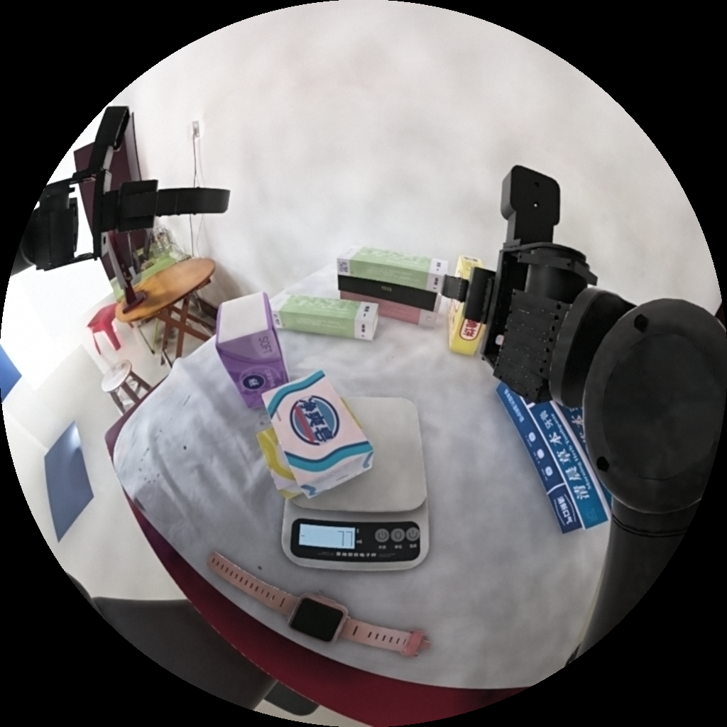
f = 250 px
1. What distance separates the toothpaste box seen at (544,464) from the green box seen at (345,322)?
About 352 mm
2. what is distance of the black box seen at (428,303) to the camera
About 405 mm
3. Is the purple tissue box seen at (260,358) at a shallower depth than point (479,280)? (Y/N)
N
